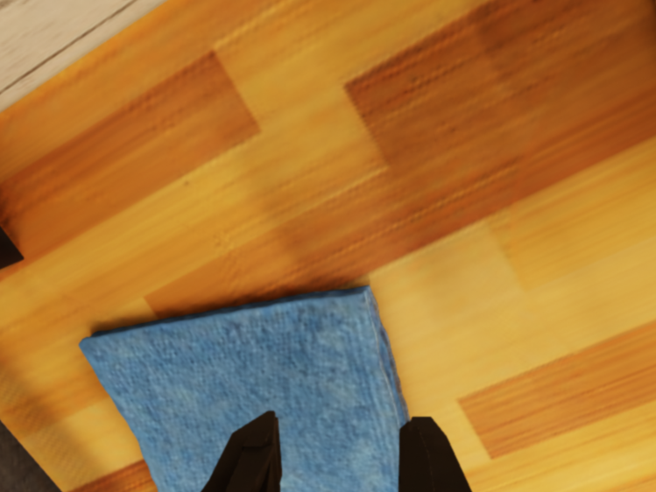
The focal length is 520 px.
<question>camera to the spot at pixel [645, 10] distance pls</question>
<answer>137 mm</answer>
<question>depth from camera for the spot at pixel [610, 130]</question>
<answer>150 mm</answer>
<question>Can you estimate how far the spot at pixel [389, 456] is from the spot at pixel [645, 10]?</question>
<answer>170 mm</answer>
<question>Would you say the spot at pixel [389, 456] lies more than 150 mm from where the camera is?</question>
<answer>yes</answer>
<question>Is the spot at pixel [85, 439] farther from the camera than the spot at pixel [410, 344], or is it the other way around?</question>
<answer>the spot at pixel [85, 439]</answer>
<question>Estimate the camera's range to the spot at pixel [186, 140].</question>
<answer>174 mm</answer>
